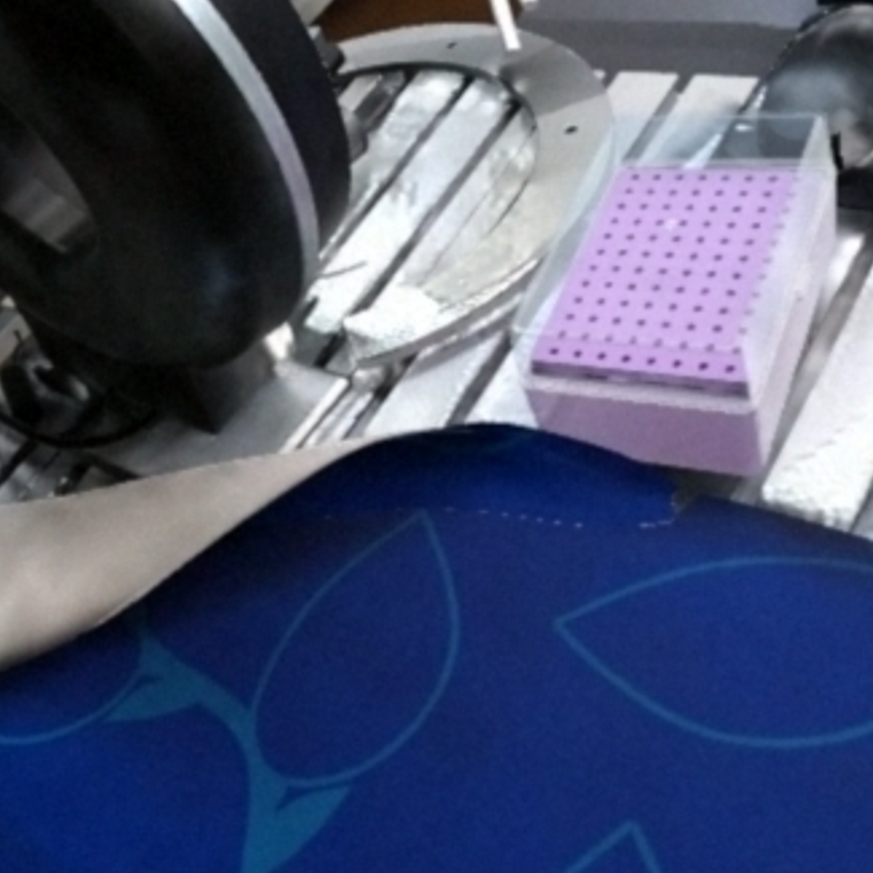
the purple pipette tip box at column 702, row 224 width estimate (metres) ... 0.102
